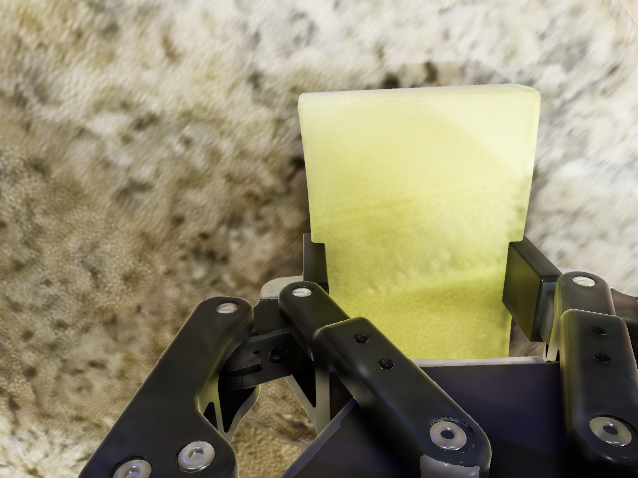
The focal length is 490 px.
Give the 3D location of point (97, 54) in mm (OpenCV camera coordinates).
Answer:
(-68, -57, 150)

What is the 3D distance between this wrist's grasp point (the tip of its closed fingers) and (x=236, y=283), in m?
0.063

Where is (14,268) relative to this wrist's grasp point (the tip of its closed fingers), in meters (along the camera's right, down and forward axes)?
(-0.142, 0.007, 0.004)

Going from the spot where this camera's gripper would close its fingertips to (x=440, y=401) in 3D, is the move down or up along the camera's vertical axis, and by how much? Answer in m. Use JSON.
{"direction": "down", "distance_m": 0.023}

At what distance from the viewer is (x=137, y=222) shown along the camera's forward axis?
171mm

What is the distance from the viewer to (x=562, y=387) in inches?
3.52

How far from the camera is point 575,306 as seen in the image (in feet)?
0.371

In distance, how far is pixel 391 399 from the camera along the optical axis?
3.20 inches

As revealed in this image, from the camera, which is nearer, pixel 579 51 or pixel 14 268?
pixel 579 51

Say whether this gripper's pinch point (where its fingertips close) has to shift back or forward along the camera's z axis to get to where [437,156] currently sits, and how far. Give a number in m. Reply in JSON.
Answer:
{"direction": "back", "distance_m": 0.029}

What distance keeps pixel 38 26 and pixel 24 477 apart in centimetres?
19.0

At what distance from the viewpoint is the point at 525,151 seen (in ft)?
0.471

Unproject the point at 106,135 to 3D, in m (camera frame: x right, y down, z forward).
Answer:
(-0.069, -0.034, 0.160)

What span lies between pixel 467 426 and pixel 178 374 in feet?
0.178

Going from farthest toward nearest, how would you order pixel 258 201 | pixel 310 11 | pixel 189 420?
pixel 258 201 > pixel 310 11 > pixel 189 420

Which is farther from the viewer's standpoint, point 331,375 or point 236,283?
point 236,283

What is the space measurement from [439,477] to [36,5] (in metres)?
0.162

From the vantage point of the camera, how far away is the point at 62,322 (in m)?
0.187

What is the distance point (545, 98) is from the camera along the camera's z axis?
0.508 ft

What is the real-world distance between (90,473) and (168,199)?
10.6 centimetres

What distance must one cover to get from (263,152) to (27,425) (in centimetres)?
15.7

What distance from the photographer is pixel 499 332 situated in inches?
6.55

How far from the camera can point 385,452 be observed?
80 mm

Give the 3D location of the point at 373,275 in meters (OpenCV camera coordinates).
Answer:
(0.018, 0.012, 0.161)

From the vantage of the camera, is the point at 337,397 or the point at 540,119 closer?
the point at 337,397

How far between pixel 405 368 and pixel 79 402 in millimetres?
167

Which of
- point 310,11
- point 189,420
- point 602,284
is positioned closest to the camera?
point 189,420
